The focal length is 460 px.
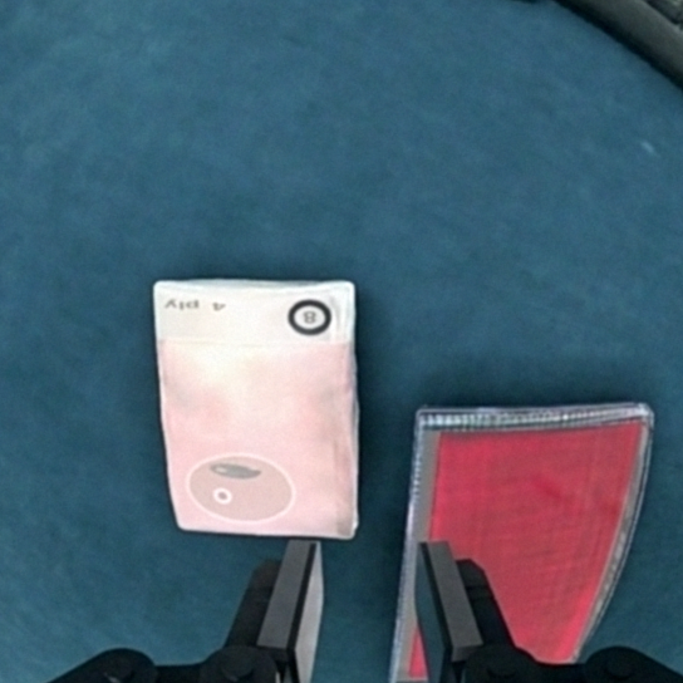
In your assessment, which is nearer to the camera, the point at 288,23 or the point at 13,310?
the point at 288,23

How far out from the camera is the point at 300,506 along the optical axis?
12.1 cm

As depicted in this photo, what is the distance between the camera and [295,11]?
11.8 centimetres

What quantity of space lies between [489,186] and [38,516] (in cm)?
21.9

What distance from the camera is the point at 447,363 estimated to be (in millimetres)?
137

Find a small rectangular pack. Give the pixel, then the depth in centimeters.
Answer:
(274,349), 11.3 centimeters

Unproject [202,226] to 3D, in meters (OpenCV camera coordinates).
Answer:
(-0.043, -0.034, 0.133)

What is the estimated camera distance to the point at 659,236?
0.125 m

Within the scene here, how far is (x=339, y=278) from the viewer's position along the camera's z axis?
0.439ft

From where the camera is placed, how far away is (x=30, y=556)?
0.166 metres

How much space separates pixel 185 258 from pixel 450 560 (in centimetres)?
11.2

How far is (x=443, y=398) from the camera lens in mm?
139

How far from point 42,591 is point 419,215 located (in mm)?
242

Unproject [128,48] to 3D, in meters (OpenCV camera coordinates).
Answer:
(-0.077, -0.098, 0.123)

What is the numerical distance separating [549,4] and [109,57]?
0.514 ft

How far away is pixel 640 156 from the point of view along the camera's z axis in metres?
0.120

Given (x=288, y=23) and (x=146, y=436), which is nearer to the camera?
(x=288, y=23)

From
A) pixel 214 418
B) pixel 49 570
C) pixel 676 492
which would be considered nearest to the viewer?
pixel 214 418
